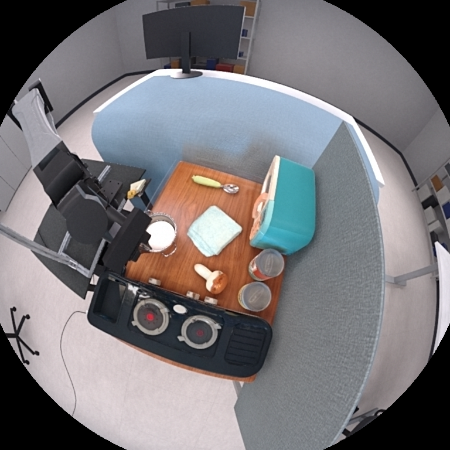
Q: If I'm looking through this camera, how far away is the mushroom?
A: 0.360m
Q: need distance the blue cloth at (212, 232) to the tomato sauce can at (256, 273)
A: 0.158m
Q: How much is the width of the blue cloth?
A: 0.121m
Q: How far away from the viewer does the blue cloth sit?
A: 0.445m
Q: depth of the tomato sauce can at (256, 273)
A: 0.364m
